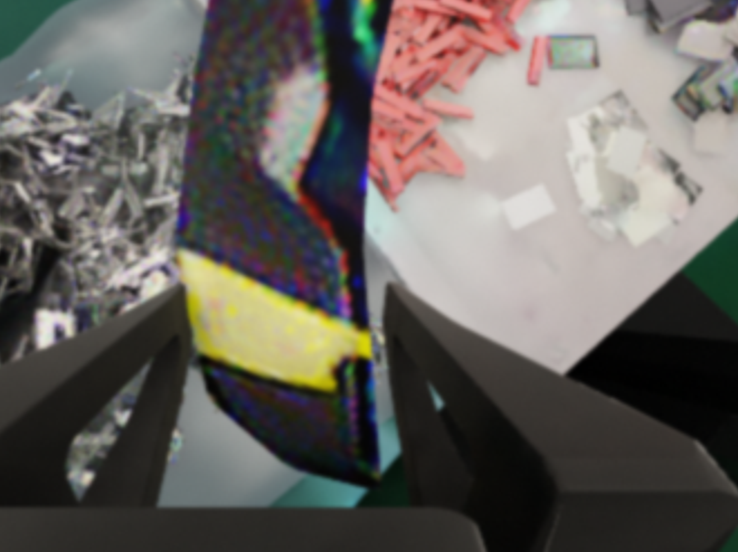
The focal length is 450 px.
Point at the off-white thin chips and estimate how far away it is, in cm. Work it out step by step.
Location: (667, 202)
Endpoints: (571, 118), (670, 240)
Span in pixels = √((670 − 571)² + (240 − 118)²) = 157 px
Real span ≈ 8.9 cm
Distance = focal length × real span ÷ span in pixels = 450 × 8.9 ÷ 157 = 25.5 cm
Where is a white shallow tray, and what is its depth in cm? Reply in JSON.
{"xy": [546, 302], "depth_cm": 24.6}
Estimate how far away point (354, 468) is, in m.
0.12
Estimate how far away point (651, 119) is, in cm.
26.3
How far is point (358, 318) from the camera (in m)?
0.11
